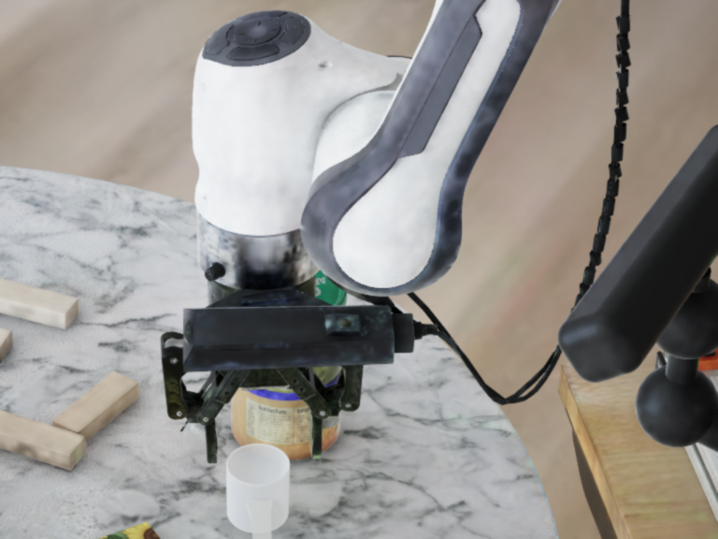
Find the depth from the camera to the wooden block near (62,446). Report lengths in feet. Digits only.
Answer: 6.1
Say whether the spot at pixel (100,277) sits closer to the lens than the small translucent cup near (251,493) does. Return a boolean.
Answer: False
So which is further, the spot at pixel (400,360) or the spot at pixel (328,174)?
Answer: spot at pixel (400,360)
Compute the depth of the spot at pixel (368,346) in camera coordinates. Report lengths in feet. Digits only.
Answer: 5.3
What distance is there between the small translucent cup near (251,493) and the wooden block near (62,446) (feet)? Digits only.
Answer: 0.5
